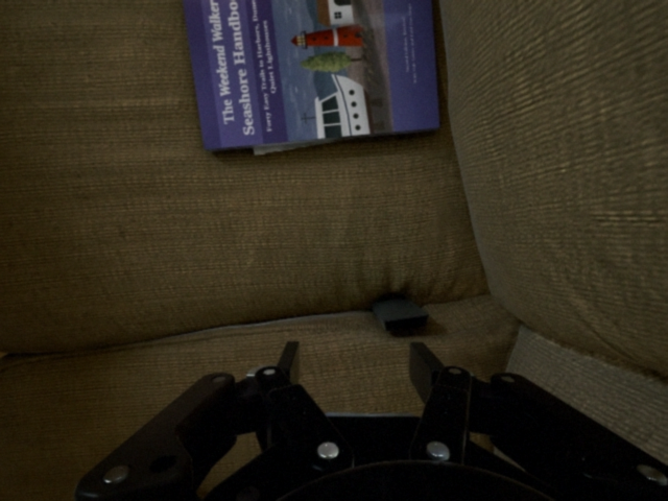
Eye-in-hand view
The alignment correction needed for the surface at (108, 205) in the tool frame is 24.2 cm to the left and 10.3 cm up.
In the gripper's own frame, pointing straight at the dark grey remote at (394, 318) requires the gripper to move down.
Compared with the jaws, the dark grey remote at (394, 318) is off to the right.
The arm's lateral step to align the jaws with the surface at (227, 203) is 12.3 cm to the left.
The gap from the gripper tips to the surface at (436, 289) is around 20.6 cm.
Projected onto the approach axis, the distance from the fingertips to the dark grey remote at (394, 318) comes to 12.4 cm.
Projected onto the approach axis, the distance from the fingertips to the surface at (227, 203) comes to 14.0 cm.
